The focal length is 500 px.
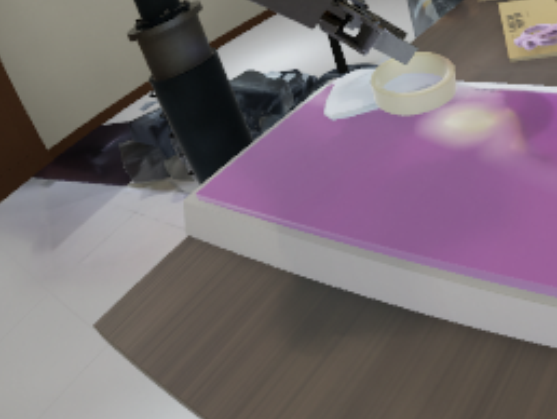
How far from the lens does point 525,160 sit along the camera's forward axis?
1.197 ft

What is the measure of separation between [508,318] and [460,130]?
20.3 centimetres

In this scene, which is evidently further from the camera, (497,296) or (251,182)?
(251,182)

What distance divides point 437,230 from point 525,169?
9.2 centimetres

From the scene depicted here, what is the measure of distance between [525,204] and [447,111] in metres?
0.173

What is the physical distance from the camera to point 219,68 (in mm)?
983

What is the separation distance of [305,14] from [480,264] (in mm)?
286

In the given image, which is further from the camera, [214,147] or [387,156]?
[214,147]

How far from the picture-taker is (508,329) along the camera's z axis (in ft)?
0.989

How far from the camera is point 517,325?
293 mm

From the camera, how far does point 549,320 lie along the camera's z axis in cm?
27.1

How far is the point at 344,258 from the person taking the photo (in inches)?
14.99

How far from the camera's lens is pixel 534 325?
0.283 meters

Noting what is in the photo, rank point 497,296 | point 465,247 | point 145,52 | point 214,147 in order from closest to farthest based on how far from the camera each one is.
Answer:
point 497,296 → point 465,247 → point 145,52 → point 214,147

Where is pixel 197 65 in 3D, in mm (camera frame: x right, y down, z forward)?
(-164, -274, 946)

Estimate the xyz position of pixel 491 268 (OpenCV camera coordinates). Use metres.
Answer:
(0.133, 0.040, 0.296)

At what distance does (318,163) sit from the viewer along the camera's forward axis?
480 mm
